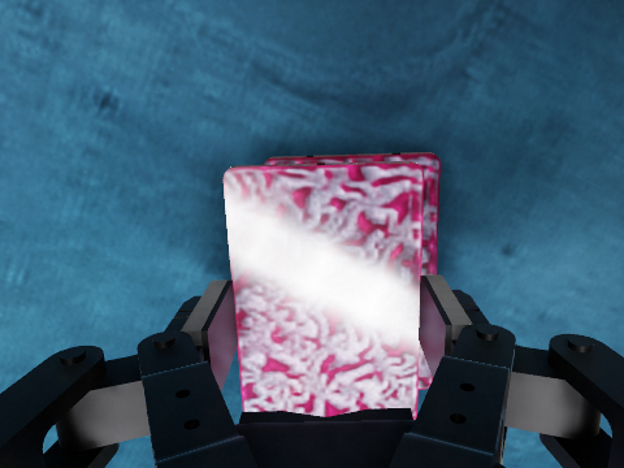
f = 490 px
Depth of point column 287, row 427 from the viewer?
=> 8.5cm
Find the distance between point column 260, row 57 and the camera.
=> 15.8cm
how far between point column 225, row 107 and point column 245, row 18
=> 2.8cm
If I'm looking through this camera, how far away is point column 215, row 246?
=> 17.6cm
